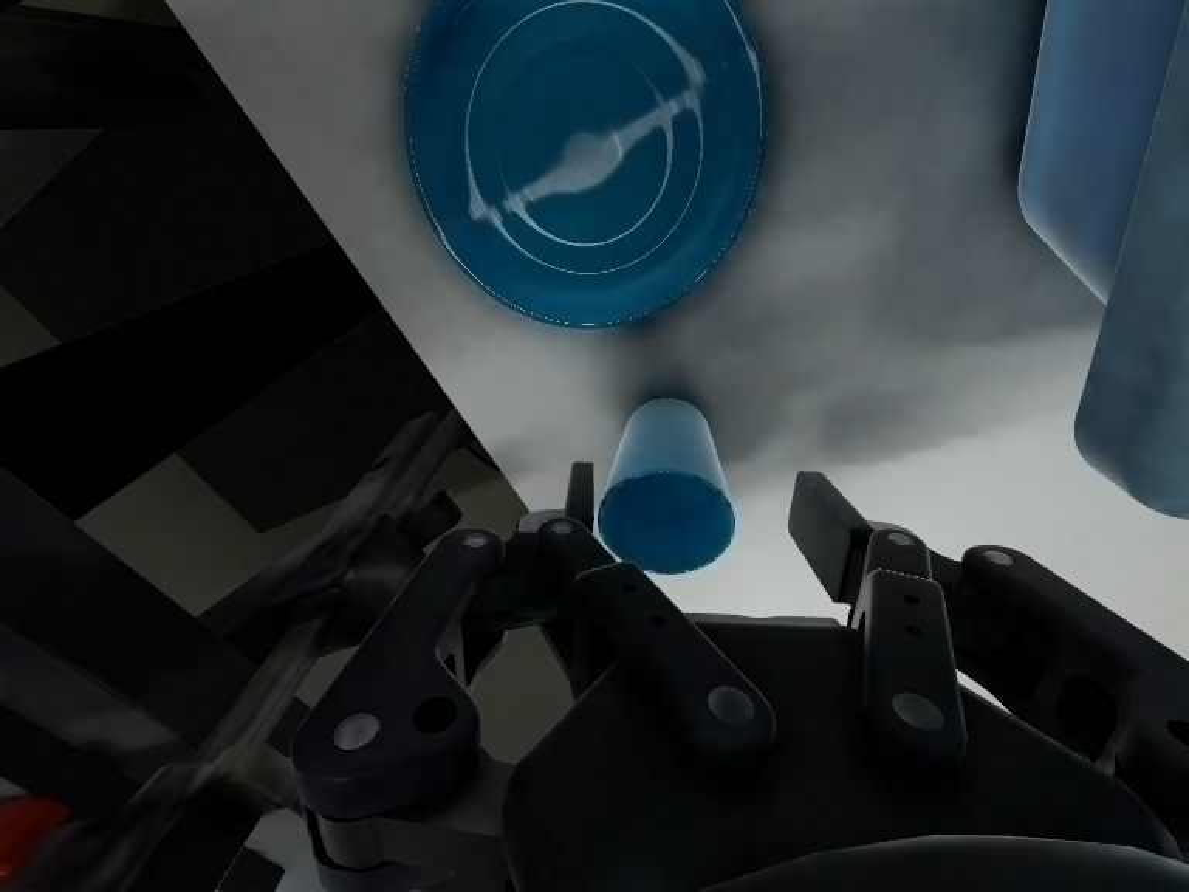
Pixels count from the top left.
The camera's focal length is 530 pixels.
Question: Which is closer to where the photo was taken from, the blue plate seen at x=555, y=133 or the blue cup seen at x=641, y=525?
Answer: The blue plate

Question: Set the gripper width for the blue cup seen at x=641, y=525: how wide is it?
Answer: 4 cm

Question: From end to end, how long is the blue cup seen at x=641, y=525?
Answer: 6 cm

